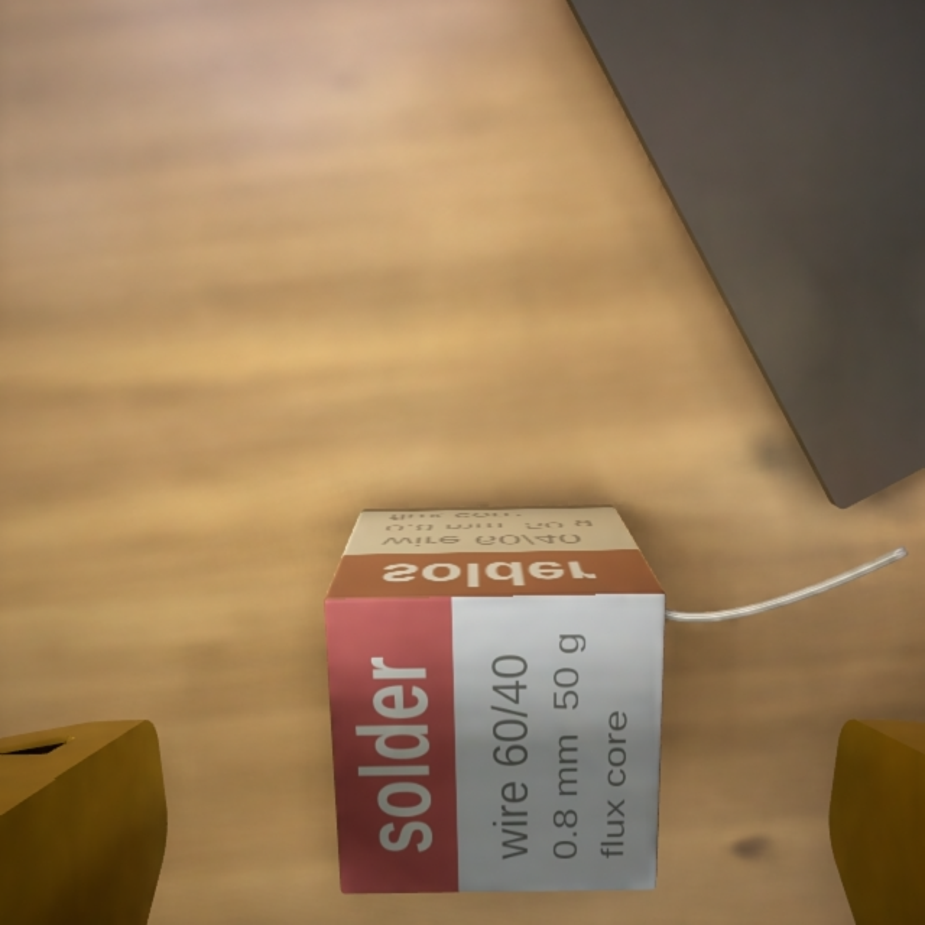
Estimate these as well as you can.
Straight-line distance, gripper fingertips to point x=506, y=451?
47 mm in a straight line.
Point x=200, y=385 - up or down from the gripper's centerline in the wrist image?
Head up to aim at point x=200, y=385.
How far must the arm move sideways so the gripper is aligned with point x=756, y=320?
34 mm right, approximately.
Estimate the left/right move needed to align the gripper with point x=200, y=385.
Roughly 39 mm left.
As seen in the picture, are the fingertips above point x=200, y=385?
No.
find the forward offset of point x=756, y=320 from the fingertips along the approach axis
That'd be 42 mm.
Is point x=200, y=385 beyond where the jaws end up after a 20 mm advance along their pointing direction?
Yes
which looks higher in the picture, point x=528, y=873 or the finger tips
In the picture, the finger tips appear higher than point x=528, y=873.
